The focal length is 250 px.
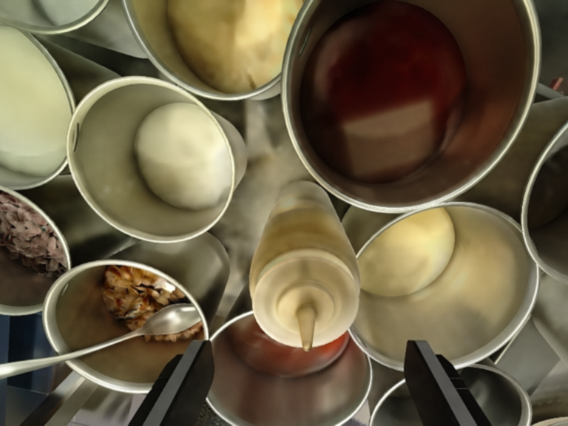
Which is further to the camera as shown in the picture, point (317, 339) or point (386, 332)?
point (386, 332)

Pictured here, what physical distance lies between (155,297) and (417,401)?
263 millimetres

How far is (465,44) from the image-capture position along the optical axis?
7.19 inches

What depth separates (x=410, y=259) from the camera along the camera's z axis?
0.290 metres

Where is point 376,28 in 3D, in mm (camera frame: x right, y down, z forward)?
(74, -144, 191)

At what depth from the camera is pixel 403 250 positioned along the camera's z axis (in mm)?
288

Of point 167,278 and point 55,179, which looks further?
point 55,179

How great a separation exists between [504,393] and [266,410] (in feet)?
0.852

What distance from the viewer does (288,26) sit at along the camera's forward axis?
0.204 m

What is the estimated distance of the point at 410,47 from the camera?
0.632 ft

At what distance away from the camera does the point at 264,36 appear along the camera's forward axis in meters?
0.207

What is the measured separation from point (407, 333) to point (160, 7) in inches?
14.34

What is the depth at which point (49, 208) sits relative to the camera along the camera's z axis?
0.757ft

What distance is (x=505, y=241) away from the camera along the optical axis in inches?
7.85

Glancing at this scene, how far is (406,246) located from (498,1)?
0.223 m

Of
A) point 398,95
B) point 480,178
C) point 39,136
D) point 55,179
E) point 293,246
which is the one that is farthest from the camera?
point 55,179

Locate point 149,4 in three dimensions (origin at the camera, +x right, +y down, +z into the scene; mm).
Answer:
(-93, -148, 190)
